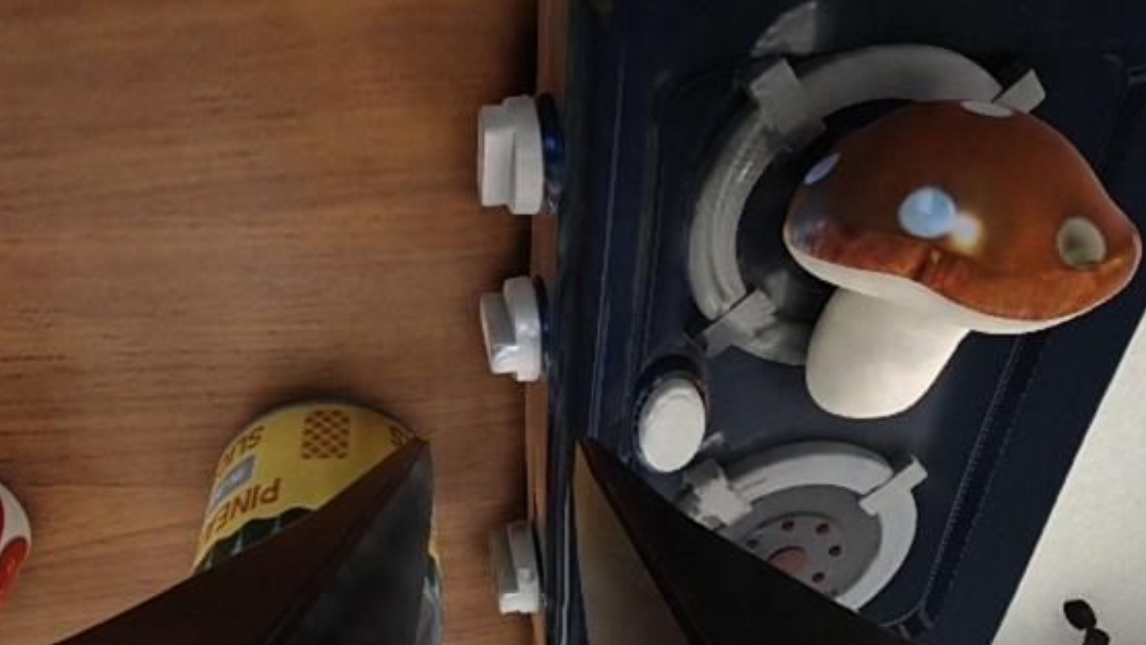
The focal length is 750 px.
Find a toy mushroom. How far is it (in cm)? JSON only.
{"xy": [1006, 227], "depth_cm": 11.8}
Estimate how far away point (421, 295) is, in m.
0.214
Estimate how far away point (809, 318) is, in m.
0.181
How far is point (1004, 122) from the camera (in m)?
0.127
